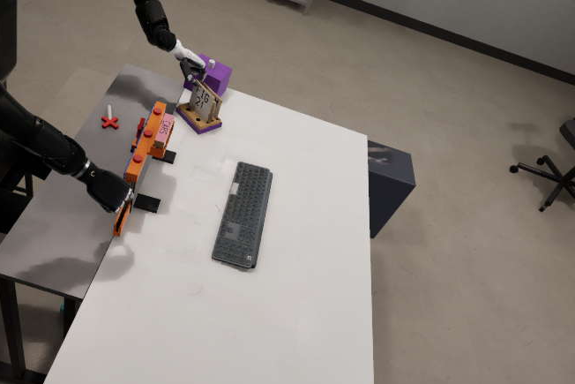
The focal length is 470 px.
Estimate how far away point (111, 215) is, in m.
1.339
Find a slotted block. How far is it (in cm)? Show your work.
Location: (194, 116)
Opposite edges: (175, 110), (214, 129)
Apparent size = sqrt((214 - 175)^2 + (129 - 110)^2) = 43 px
Physical size: about 15.7 cm
Depth = focal length * physical size / apparent size = 470 * 15.7 / 43 = 171.6 cm
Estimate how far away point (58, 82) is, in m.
2.810
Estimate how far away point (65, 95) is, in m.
2.749
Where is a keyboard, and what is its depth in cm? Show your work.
Location: (250, 180)
Opposite edges: (224, 209), (264, 220)
Apparent size = sqrt((264 - 224)^2 + (220 - 209)^2) = 41 px
Physical size: about 12.9 cm
Depth = focal length * physical size / apparent size = 470 * 12.9 / 41 = 147.9 cm
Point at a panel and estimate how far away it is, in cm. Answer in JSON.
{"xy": [146, 136], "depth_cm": 134.0}
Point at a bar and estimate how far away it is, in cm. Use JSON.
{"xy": [168, 117], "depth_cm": 135.3}
